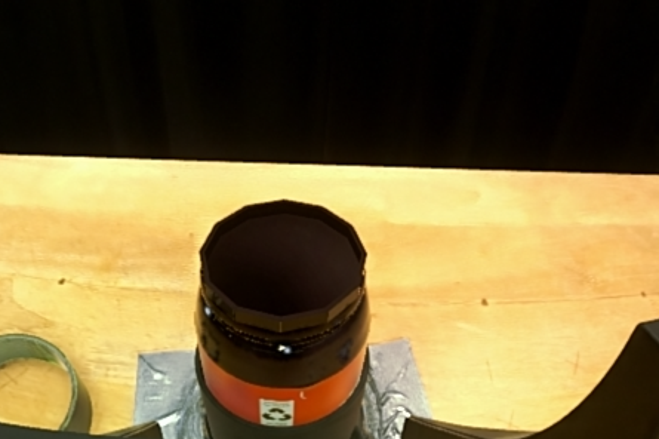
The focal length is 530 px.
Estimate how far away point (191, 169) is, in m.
0.453
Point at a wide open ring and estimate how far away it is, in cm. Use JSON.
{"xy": [28, 346], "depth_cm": 28.3}
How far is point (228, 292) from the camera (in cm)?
17.9
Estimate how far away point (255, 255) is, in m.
0.193
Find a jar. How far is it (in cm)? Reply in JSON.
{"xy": [270, 288], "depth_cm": 18.0}
